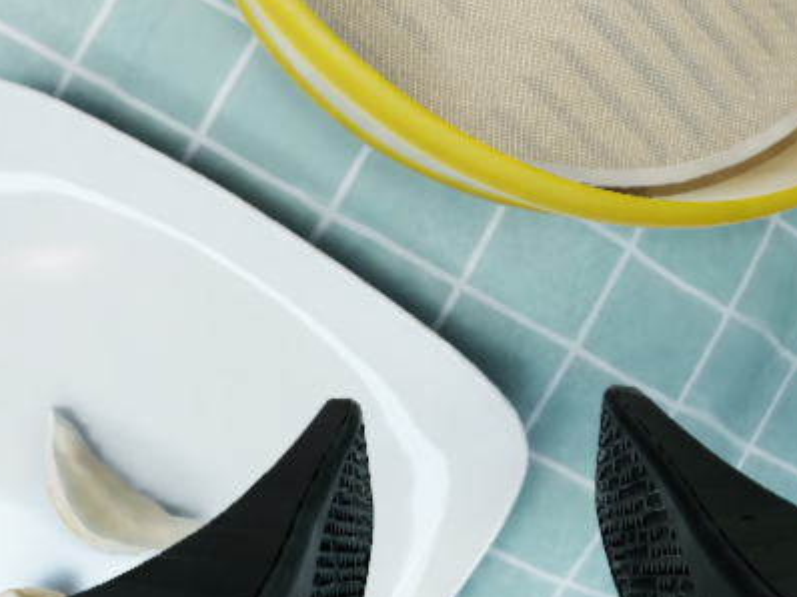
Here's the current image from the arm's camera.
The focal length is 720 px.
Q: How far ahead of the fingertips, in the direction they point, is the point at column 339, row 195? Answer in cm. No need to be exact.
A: 11 cm
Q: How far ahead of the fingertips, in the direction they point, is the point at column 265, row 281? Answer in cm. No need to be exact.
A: 10 cm
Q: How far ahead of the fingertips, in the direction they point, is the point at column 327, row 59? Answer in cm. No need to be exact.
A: 5 cm
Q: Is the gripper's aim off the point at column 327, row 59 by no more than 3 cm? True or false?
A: false
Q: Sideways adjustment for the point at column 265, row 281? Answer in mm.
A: 59 mm to the left
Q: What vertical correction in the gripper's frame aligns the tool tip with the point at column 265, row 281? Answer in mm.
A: 13 mm down
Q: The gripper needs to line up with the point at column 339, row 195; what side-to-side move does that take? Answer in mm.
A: 38 mm to the left
